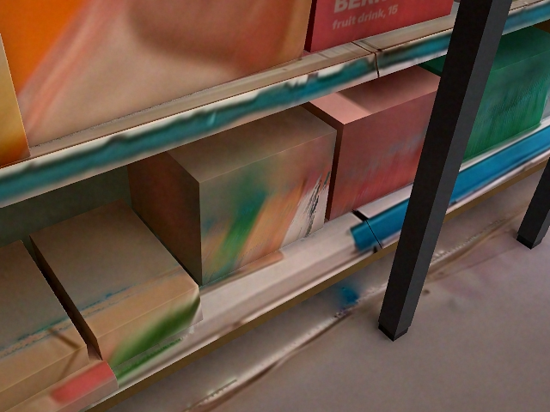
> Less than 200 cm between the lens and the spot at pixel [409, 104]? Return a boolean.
true
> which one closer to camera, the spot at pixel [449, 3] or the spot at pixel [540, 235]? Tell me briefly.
The spot at pixel [449, 3] is nearer.
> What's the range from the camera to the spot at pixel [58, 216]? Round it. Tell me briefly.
Around 105 cm.
